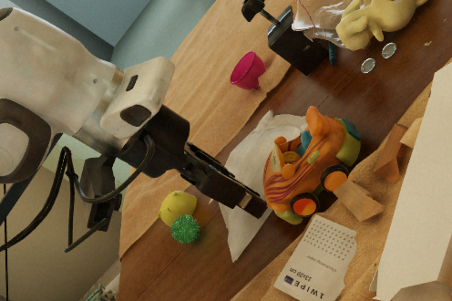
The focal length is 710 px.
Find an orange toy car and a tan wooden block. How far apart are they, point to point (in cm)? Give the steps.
Orange toy car: at (335, 141), depth ≈ 71.2 cm
Tan wooden block: at (346, 191), depth ≈ 66.3 cm
Offset across the image ≈ 4.8 cm
Depth offset = 71.2 - 66.3 = 4.9 cm
Total distance = √(offset across the image² + depth offset²) = √(4.8² + 4.9²) = 6.9 cm
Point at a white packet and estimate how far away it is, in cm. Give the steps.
Position in the image: (322, 277)
Opposite edges: (300, 300), (342, 225)
Span in pixels = √((342 - 300)² + (300 - 225)²) = 86 px
Physical span ≈ 7.9 cm
Distance from the camera = focal length × physical span / span in pixels = 710 × 7.9 / 86 = 65.2 cm
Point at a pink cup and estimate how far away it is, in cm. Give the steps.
Position in the image: (252, 68)
Opposite edges: (241, 88), (256, 54)
Span in pixels = √((256 - 241)² + (88 - 54)²) = 37 px
Physical span ≈ 5.5 cm
Distance from the camera = focal length × physical span / span in pixels = 710 × 5.5 / 37 = 105.5 cm
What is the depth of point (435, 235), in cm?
49.2
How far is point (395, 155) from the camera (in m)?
0.65
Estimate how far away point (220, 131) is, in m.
1.09
